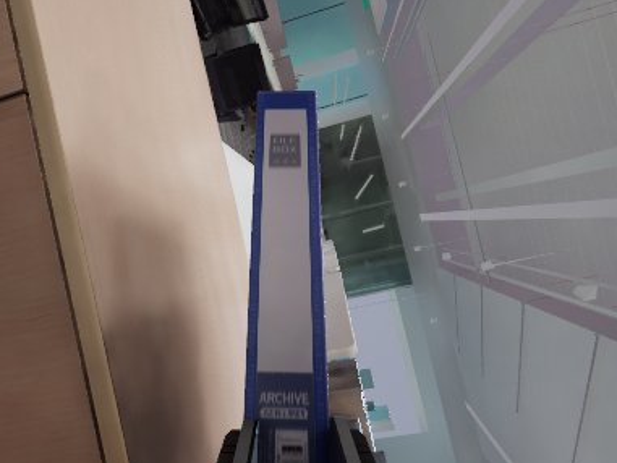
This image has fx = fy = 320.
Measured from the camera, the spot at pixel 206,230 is 44 cm away.
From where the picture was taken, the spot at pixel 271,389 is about 14 cm away.
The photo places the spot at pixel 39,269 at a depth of 21 cm.
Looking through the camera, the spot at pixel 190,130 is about 46 cm away.
